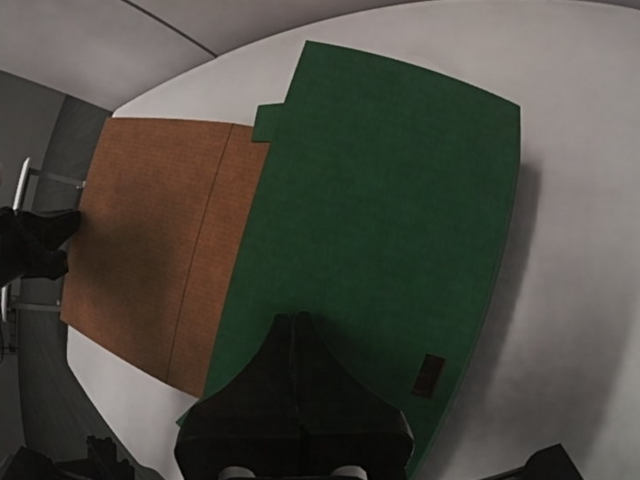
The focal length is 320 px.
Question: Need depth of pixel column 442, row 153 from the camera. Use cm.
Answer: 12.6 cm.

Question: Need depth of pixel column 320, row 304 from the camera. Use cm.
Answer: 12.5 cm.

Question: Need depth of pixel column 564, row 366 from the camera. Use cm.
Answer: 14.3 cm.

